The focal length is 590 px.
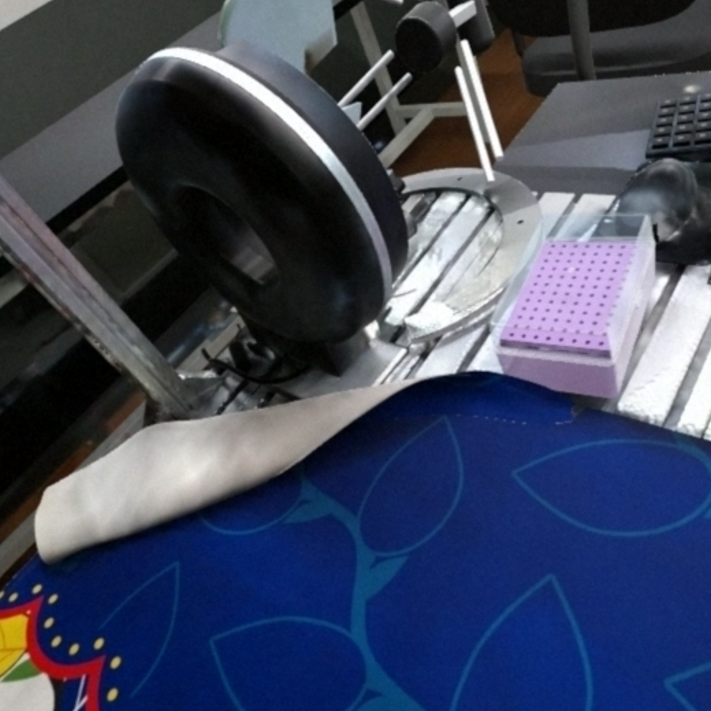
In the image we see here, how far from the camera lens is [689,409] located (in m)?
0.37

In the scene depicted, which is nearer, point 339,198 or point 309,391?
point 339,198

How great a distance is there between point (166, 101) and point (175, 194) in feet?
0.30

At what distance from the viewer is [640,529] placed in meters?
0.33

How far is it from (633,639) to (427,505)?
14.8cm

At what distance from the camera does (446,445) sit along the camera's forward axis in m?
0.43

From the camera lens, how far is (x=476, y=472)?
40.3 cm

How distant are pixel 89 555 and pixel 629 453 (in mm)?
424

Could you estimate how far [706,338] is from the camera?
0.42 metres

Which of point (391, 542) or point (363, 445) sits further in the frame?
point (363, 445)

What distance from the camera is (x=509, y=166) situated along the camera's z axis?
68.3 centimetres

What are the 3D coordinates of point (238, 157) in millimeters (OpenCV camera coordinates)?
(-70, -119, 370)

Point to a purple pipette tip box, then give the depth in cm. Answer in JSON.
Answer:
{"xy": [587, 270], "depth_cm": 40.6}

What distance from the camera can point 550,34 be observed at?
127.1 centimetres

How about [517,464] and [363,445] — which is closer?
[517,464]

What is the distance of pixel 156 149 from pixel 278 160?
0.10 meters

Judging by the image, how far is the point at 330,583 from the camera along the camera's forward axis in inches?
15.35

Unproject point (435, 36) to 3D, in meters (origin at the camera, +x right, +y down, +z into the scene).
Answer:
(0.075, -0.297, 0.559)
